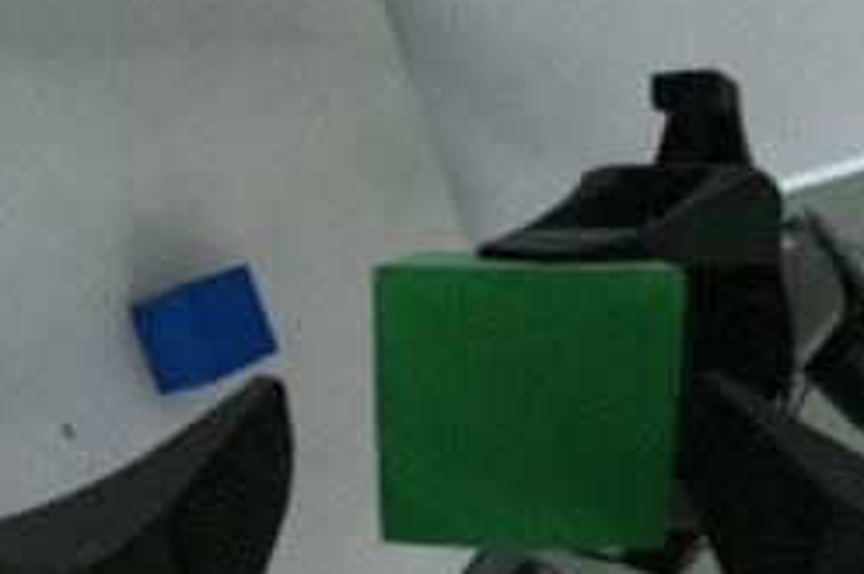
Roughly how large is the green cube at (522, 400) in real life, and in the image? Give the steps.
Real size ≈ 4.9 cm
Edges: (375, 400), (677, 400)
Size in the image = 677 − 375 = 302 px
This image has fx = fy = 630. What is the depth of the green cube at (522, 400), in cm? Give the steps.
Distance = focal length × real size ÷ size in the image = 630 × 4.9 ÷ 302 = 10.2 cm
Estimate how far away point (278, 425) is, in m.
0.106
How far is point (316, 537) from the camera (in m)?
0.368
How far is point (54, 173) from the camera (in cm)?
26.8
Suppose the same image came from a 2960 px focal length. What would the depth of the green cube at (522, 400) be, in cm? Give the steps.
Distance = focal length × real size ÷ size in the image = 2960 × 4.9 ÷ 302 = 48.0 cm
